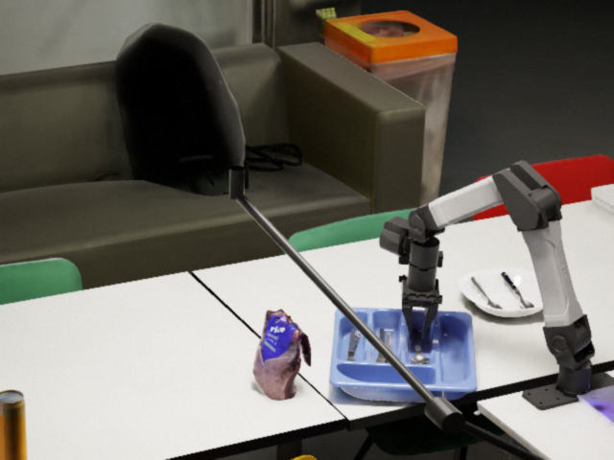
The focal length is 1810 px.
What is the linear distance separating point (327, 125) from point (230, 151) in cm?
38.4

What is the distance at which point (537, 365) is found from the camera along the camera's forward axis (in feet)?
12.031

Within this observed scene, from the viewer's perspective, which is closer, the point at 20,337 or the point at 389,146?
the point at 20,337

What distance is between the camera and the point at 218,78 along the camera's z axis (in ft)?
17.929

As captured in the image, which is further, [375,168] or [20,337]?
[375,168]

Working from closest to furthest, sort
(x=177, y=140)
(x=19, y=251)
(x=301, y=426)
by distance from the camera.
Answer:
(x=301, y=426) → (x=19, y=251) → (x=177, y=140)

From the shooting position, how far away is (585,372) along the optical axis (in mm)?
3475

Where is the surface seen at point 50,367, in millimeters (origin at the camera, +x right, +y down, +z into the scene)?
(-510, 274, 3607)

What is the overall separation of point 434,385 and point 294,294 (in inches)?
22.54

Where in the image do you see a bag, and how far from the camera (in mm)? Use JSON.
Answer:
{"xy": [271, 363], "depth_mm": 3483}

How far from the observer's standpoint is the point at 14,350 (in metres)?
3.674

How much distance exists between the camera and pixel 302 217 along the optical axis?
530.3 cm

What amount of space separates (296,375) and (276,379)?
125 millimetres

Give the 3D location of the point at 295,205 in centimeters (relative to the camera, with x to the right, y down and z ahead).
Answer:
(-3.2, -7.2, 531.2)

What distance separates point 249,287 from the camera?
3.982m

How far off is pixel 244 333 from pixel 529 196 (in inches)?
28.13

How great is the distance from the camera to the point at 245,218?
205.94 inches

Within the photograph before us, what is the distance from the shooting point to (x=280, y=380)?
3.482 metres
